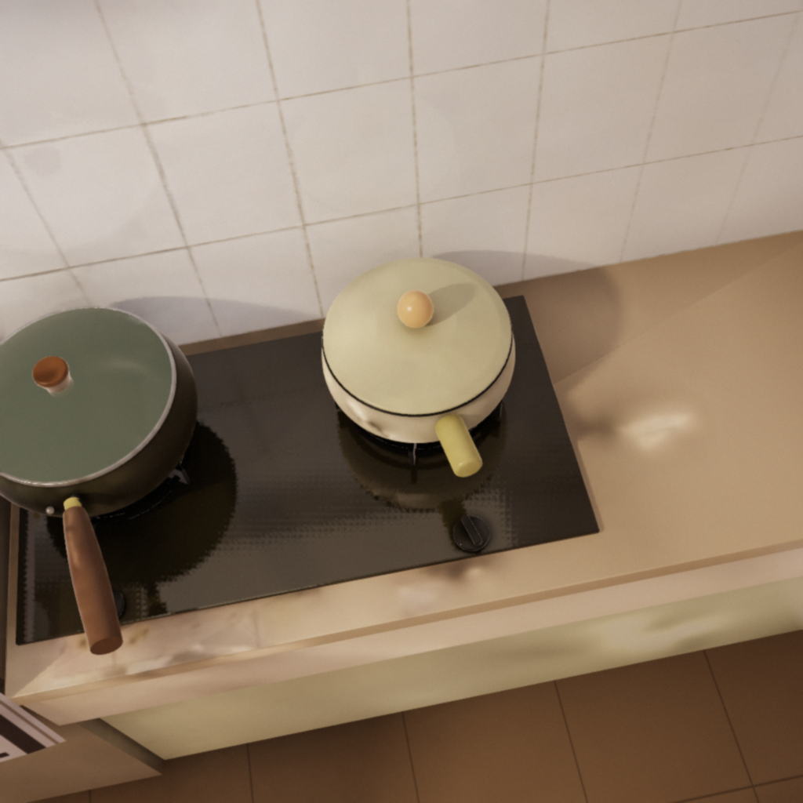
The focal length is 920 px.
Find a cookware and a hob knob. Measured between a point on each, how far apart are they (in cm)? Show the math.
Cookware: at (408, 331), depth ≈ 112.4 cm
Hob knob: at (463, 530), depth ≈ 115.8 cm
Gap in the image plane ≈ 25.8 cm
Depth gap = 115.8 − 112.4 = 3.4 cm
Straight-line distance = √(gap in the image plane² + depth gap²) = √(25.8² + 3.4²) = 26.0 cm
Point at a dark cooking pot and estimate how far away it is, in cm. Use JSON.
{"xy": [179, 423], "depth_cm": 109.7}
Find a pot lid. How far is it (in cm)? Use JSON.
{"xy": [75, 412], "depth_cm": 105.4}
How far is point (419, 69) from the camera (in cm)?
101.8
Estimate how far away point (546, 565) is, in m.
1.15
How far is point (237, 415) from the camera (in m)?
1.27
